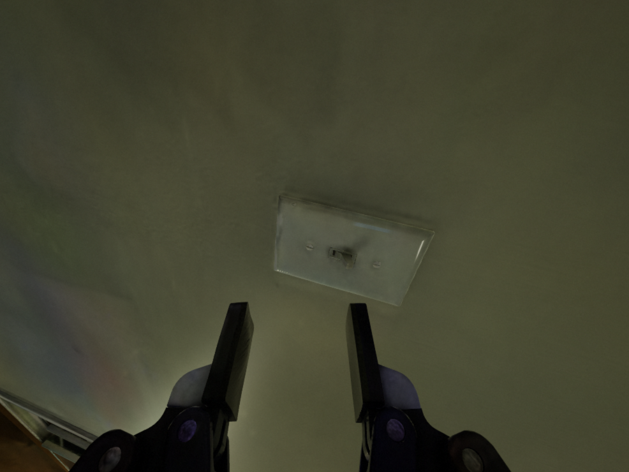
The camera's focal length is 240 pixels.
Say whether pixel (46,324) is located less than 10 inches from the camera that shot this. Nope.
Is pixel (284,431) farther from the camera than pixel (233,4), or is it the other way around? Pixel (284,431).
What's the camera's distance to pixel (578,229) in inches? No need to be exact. Around 6 inches.
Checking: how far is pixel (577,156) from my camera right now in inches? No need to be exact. Around 6 inches.
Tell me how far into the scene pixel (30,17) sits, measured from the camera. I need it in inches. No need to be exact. Around 7 inches.
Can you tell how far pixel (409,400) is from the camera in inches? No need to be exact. Around 3 inches.
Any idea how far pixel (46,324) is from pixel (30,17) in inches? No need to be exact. Around 21 inches.
